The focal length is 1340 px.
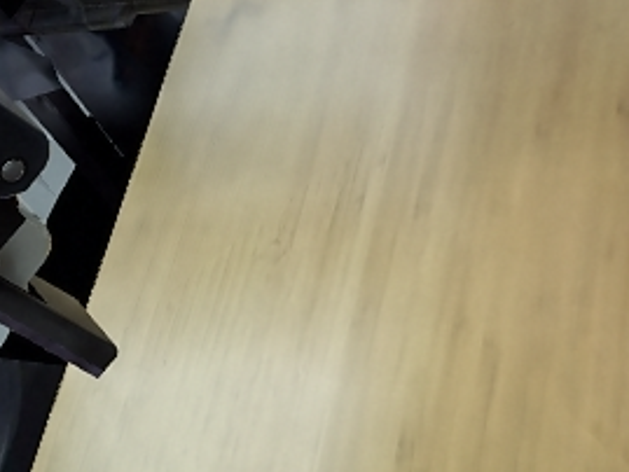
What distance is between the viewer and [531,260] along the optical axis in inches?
24.59

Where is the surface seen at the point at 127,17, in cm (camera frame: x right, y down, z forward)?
(-18.2, -21.3, 132.2)

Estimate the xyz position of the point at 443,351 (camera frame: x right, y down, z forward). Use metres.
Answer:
(0.059, 0.053, 0.614)

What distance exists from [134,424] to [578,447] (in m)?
0.220

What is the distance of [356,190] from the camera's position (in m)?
0.689

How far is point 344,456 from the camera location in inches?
23.70

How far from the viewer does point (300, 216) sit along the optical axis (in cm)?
69.4

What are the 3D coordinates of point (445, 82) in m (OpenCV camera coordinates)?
(0.069, -0.081, 0.709)

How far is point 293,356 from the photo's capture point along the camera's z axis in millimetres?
644

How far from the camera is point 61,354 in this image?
0.862 feet

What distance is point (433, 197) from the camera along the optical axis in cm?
66.8

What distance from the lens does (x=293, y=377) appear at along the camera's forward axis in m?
0.637

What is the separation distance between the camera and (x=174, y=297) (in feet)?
2.276
